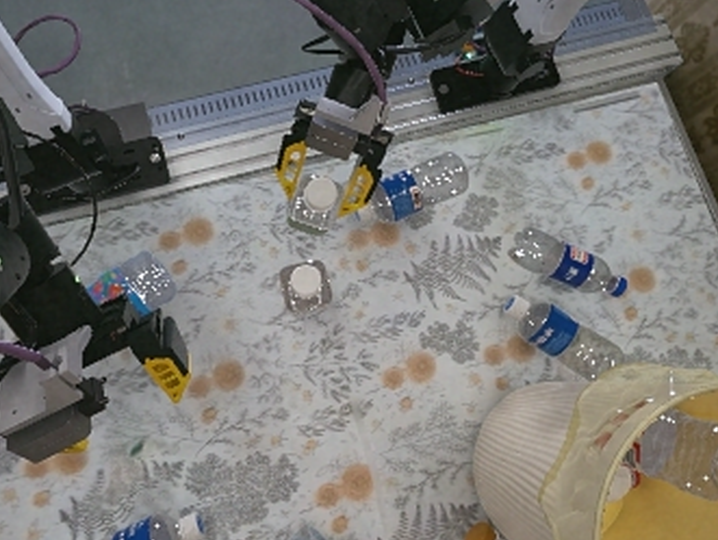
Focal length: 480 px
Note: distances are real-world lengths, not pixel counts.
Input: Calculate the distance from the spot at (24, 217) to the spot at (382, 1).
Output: About 31.9cm apart.
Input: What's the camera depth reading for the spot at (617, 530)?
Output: 64.9cm or so.
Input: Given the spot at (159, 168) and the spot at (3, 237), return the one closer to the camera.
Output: Pretty sure it's the spot at (3, 237).
